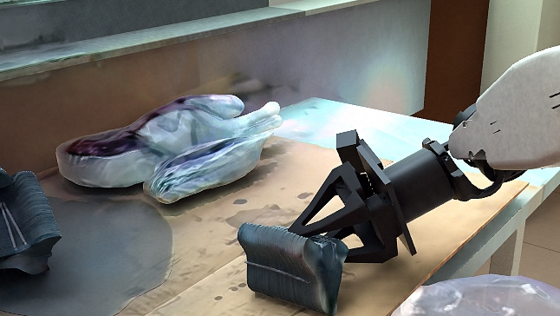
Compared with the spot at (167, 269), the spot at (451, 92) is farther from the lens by 135.6 cm.
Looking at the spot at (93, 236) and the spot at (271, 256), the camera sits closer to the spot at (271, 256).
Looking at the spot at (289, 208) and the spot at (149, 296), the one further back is the spot at (289, 208).
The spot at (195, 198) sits 84.9 cm from the camera.
